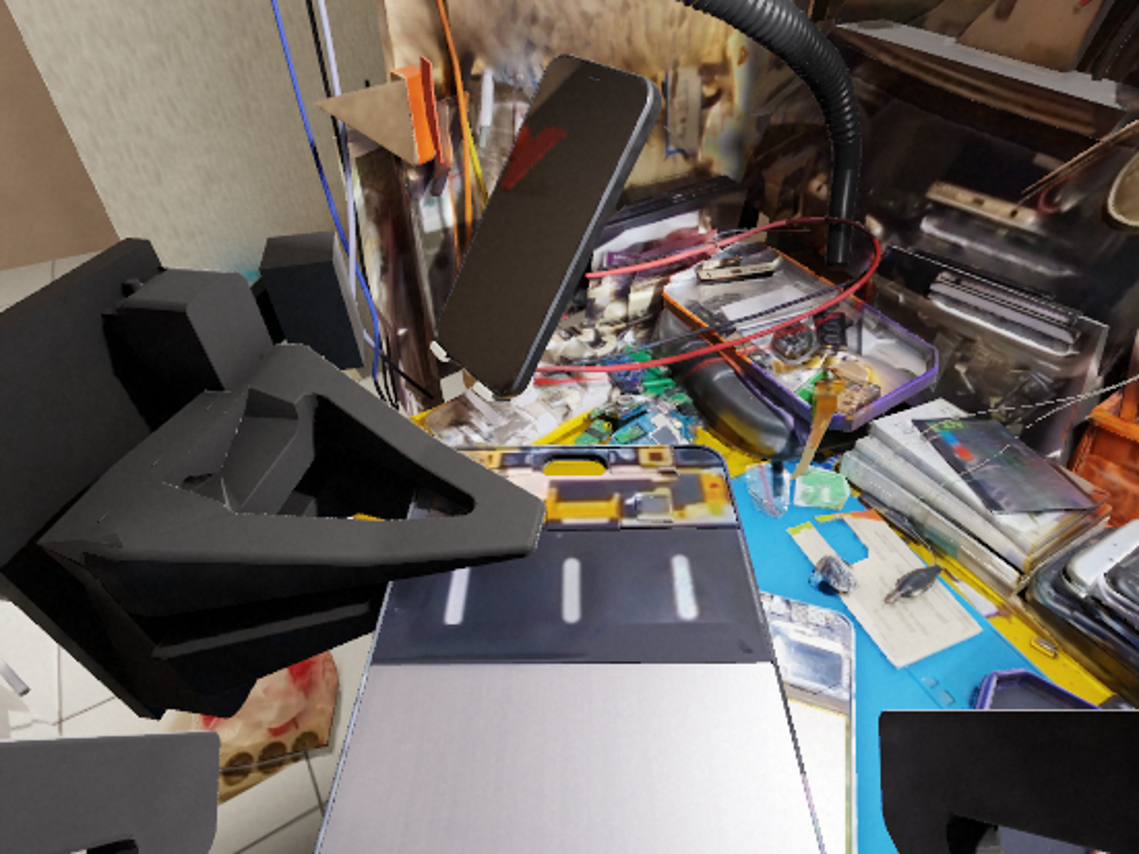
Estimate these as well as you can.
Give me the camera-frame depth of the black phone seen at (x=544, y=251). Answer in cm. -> Roughly 31.3 cm
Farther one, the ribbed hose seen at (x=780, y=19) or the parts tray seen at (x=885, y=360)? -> The parts tray
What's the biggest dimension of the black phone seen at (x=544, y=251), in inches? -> Roughly 6.8 in
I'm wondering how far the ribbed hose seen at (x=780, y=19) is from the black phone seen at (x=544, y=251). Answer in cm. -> Roughly 15.2 cm
